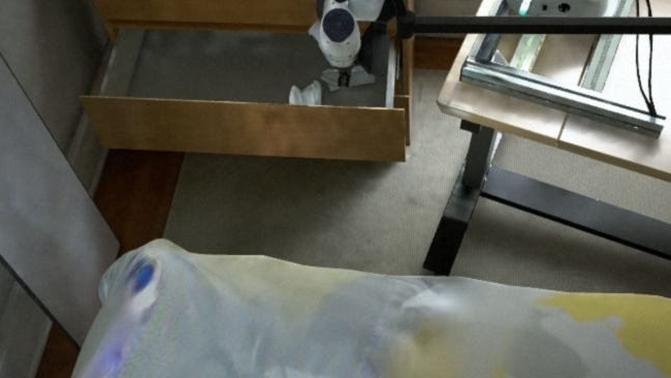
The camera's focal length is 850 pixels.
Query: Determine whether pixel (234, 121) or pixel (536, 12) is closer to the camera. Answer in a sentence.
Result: Comparing pixel (234, 121) with pixel (536, 12), the nearer to the camera is pixel (536, 12).
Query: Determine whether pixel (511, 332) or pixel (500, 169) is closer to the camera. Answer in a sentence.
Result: Comparing pixel (511, 332) with pixel (500, 169), the nearer to the camera is pixel (511, 332).
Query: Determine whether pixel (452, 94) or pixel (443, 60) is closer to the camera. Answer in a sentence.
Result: Comparing pixel (452, 94) with pixel (443, 60), the nearer to the camera is pixel (452, 94).
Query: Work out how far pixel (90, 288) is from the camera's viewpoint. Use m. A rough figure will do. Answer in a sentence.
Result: Pixel (90, 288) is at a depth of 2.2 metres.
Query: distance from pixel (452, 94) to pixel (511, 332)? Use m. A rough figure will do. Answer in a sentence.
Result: As the crow flies, pixel (452, 94) to pixel (511, 332) is 0.5 metres.
